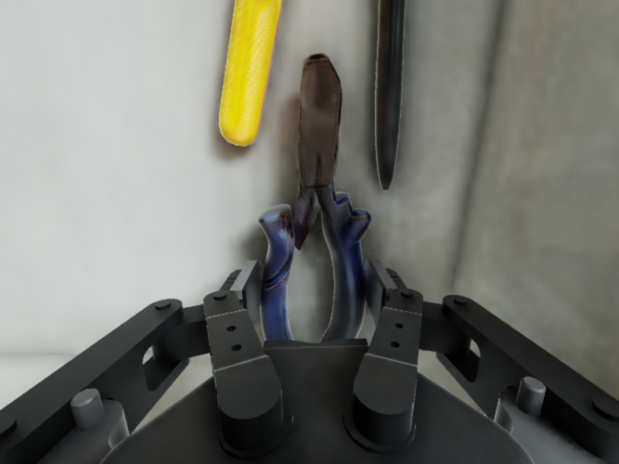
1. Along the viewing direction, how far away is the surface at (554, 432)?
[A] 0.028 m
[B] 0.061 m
B
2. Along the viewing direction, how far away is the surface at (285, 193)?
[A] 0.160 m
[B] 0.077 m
A
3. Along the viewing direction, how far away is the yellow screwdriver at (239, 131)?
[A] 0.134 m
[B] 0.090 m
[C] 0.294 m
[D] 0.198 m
A
